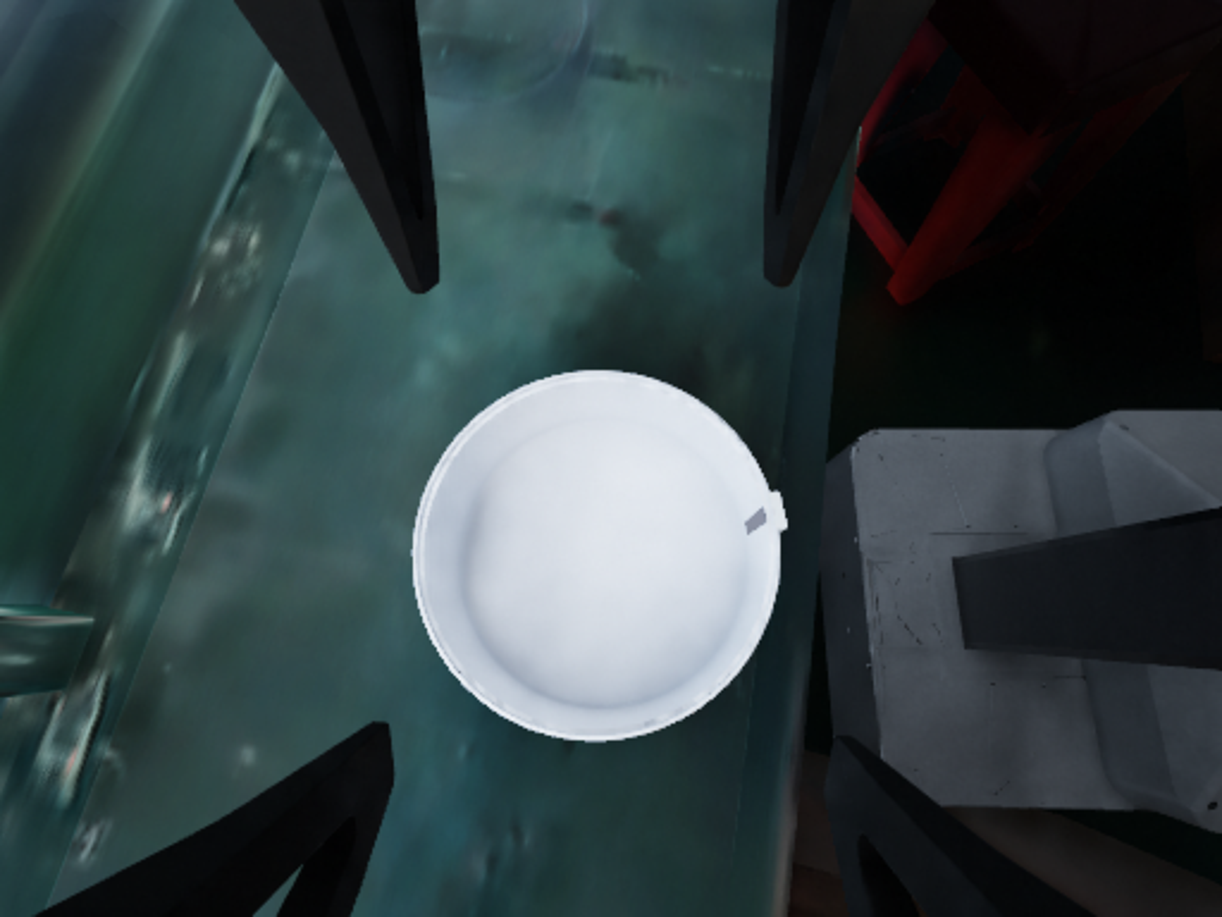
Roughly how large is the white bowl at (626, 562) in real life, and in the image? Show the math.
Physical size ≈ 17.3 cm
Edge pixels: (465, 686), (727, 424)
Apparent size = √((727 − 465)² + (686 − 424)²) = 371 px
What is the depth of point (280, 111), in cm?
44.0
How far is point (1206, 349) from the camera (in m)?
1.151
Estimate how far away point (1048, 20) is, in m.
0.775
